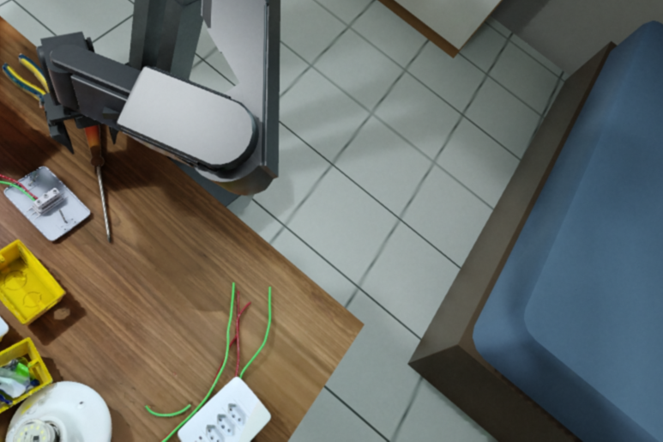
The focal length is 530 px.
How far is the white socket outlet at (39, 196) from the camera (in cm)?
91.6
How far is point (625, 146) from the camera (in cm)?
191.9
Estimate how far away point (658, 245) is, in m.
1.72
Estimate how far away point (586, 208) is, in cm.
170.5
